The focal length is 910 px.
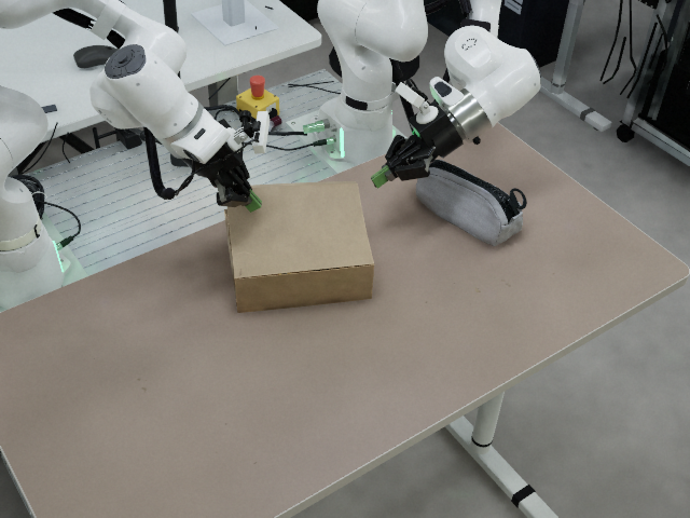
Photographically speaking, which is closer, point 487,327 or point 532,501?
point 487,327

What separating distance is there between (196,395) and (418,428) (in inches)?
14.12

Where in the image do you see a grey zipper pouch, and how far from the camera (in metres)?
(481,207), 1.727 metres

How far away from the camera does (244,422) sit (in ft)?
4.707

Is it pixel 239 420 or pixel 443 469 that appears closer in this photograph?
pixel 239 420

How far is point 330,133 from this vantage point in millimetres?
2138

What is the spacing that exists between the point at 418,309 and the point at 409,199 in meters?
0.298

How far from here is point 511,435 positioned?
2493 millimetres

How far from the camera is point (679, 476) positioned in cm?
241.7

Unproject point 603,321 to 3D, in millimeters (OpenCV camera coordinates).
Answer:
(455, 109, 1613)

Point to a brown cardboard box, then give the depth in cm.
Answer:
(321, 210), 163.4 cm

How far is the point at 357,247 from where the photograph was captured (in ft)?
5.235

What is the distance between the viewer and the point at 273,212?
1616 mm

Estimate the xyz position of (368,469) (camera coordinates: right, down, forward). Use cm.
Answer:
(3.6, 32.3, 140.2)

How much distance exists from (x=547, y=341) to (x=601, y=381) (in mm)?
1151

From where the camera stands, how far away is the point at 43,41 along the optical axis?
7.446 ft

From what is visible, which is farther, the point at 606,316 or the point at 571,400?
the point at 571,400

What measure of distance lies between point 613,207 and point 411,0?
1602 millimetres

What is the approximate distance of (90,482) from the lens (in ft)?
4.426
